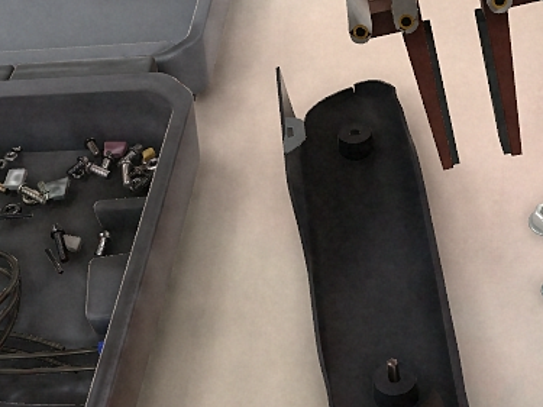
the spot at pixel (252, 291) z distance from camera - 55.0cm
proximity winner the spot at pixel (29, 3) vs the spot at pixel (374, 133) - The spot at pixel (374, 133)
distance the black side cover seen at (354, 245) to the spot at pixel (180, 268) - 9.3cm
